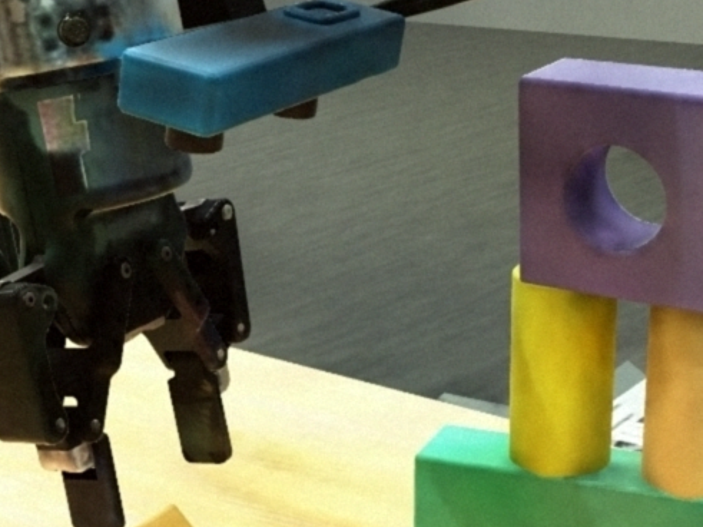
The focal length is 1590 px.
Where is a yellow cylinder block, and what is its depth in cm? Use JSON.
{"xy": [571, 438], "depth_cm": 59.0}
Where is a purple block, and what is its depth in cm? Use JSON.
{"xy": [630, 257], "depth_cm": 54.8}
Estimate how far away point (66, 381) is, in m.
0.58
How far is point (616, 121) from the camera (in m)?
0.54
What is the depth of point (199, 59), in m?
0.50
